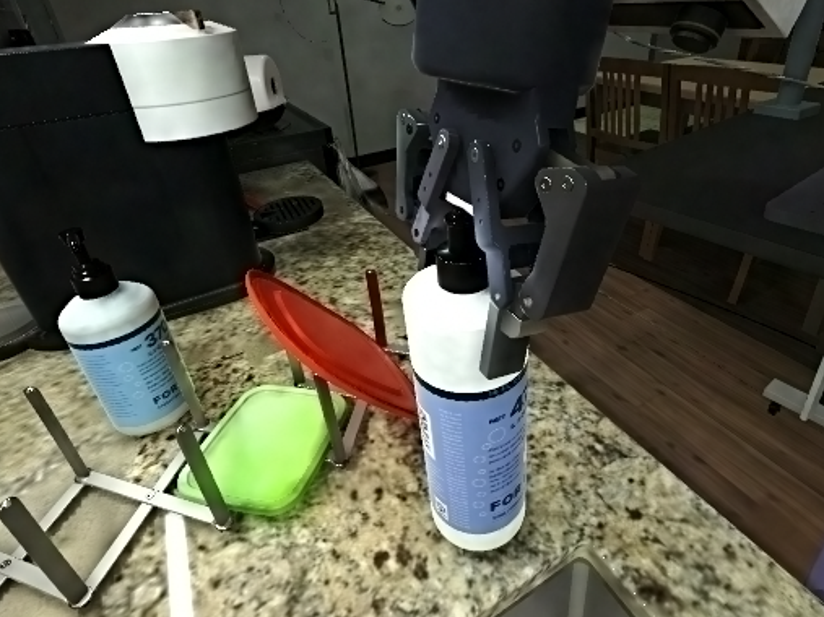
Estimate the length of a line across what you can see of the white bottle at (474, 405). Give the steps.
Actual size ~ 5.8 cm
Endpoints: (417, 413), (526, 398)
Size in the image = sqrt((526 - 417)**2 + (413 - 398)**2) = 110 px
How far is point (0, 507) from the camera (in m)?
0.250
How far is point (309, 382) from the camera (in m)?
0.444
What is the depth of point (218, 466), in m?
0.365
